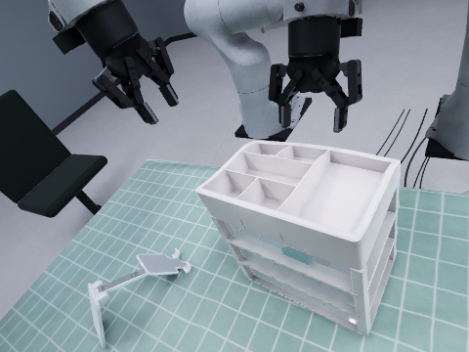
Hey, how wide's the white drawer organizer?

12.0 inches.

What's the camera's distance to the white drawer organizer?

12.5 inches.

